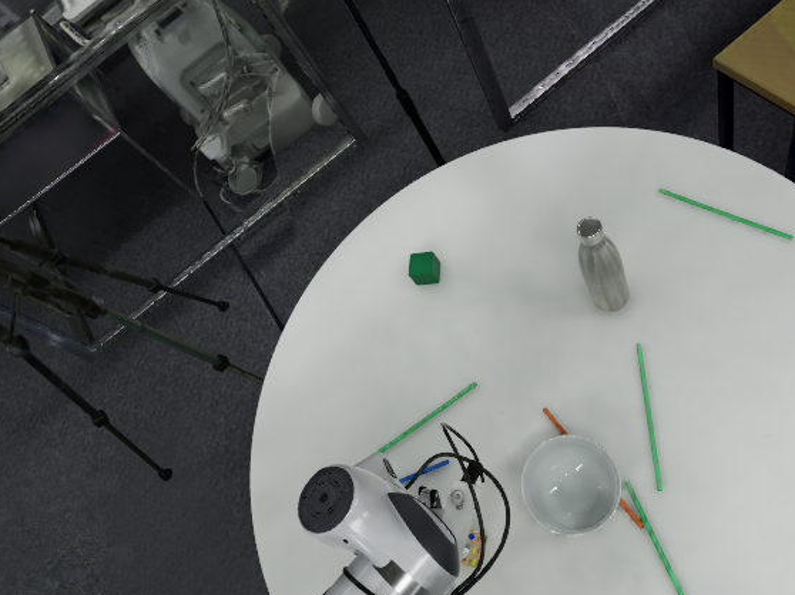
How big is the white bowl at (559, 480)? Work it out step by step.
True span ≈ 15.3 cm
Edge pixels: (534, 449), (606, 521)
Span in pixels = √((606 − 534)² + (521 − 449)²) = 102 px
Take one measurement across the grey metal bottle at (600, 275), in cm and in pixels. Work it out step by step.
True span ≈ 6.8 cm
Edge pixels: (584, 281), (623, 268)
Span in pixels = √((623 − 584)² + (281 − 268)²) = 41 px
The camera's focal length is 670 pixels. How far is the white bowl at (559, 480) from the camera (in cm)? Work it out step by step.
Depth = focal length × true span / span in pixels = 670 × 15.3 / 102 = 100.5 cm
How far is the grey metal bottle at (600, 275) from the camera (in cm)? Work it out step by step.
Depth = focal length × true span / span in pixels = 670 × 6.8 / 41 = 111.1 cm
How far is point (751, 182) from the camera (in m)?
1.23
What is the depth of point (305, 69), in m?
2.27
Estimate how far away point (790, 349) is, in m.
1.09
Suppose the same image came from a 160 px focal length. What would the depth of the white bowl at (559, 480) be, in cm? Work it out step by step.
Depth = focal length × true span / span in pixels = 160 × 15.3 / 102 = 24.0 cm
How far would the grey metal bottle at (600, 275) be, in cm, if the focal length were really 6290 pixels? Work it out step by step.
Depth = focal length × true span / span in pixels = 6290 × 6.8 / 41 = 1043.2 cm
